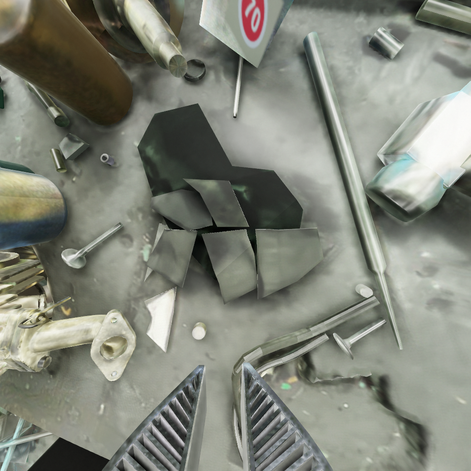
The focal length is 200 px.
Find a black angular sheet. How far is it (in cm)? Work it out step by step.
Location: (180, 150)
Edges: (150, 206), (296, 199)
Size in the image = sqrt((296 - 150)^2 + (206 - 199)^2) = 146 px
Real size: about 12.6 cm
Distance from the camera = focal length * real size / size in the image = 200 * 12.6 / 146 = 17.3 cm
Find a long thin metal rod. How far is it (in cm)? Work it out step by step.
Location: (336, 138)
Edges: (308, 34), (401, 349)
Size in the image = sqrt((401 - 308)^2 + (349 - 34)^2) = 328 px
Real size: about 26.7 cm
Distance from the camera = focal length * real size / size in the image = 200 * 26.7 / 328 = 16.3 cm
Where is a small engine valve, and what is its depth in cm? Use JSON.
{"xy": [75, 261], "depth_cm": 19.0}
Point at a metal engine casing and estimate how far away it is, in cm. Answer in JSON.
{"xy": [22, 329], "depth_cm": 15.9}
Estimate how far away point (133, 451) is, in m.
0.064
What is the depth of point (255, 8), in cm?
13.9
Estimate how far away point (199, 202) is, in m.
0.152
